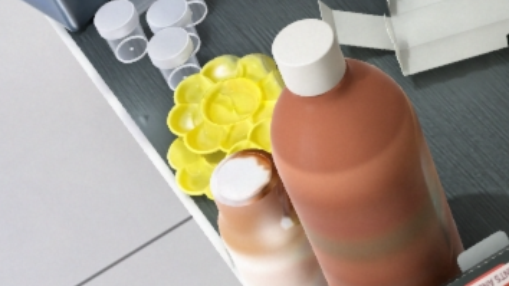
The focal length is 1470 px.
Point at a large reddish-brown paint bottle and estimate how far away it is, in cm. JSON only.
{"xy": [368, 217], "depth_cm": 71.4}
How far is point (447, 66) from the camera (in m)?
0.923
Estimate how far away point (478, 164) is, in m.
0.869
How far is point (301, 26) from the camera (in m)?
0.680
